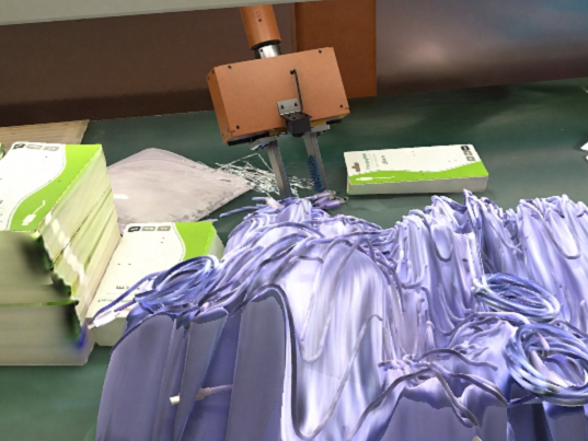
[INFO] true distance point (267, 232) to point (136, 254): 19.3cm
[INFO] true distance point (46, 298) to point (353, 273): 29.1cm
[INFO] true distance point (203, 370) to point (403, 398): 16.0cm
[INFO] point (46, 298) camera distance: 77.1cm
[INFO] point (267, 232) depth from viewpoint: 78.0cm
[INFO] distance from camera to point (136, 254): 90.2cm
[INFO] camera-to-point (403, 398) distance: 59.9cm
[INFO] range to point (353, 273): 69.9cm
